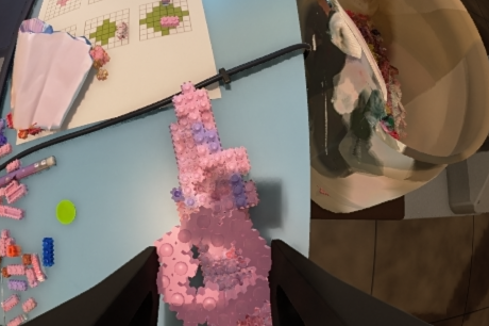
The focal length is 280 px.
The pink block assembly is roughly 36 millimetres across.
The crumpled pink paper at 44,61 and the pink block assembly at 220,238 sit about 233 millimetres from each other.
The pink block assembly has a depth from the camera of 86 millimetres.
From the viewpoint of this photo, the crumpled pink paper at 44,61 is 197 millimetres away.
The purple pencil at 31,170 has a depth from the camera of 201 millimetres.
